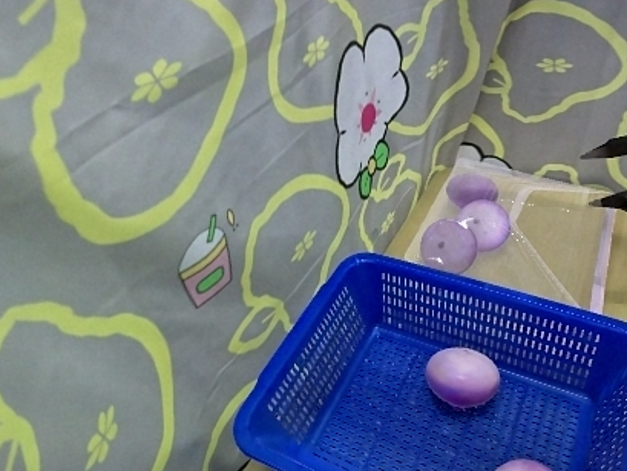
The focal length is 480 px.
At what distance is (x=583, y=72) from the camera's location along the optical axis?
0.646m

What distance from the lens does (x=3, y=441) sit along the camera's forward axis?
27.9cm

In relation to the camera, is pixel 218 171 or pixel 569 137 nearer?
pixel 218 171

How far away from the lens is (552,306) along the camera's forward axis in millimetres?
470

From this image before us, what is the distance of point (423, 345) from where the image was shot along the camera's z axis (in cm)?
58.7

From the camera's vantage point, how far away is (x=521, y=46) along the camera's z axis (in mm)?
668

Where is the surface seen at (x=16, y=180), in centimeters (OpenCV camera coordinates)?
(-16.0, -3.0, 28.3)

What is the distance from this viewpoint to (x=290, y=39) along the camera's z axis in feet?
1.515

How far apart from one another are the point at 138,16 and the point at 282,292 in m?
0.307

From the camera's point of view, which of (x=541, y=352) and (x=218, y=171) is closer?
(x=218, y=171)

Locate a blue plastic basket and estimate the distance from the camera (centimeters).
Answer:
(364, 272), 58.7 centimeters

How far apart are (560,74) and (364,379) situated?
1.703 ft

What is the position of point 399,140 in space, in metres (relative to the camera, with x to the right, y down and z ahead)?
(0.133, -0.144, 0.712)

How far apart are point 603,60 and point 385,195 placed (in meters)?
0.360

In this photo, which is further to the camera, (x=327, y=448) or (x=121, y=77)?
(x=327, y=448)

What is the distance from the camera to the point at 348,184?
61.1 cm

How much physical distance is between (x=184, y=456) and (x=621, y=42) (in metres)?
0.715

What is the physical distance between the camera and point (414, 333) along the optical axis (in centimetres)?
59.5
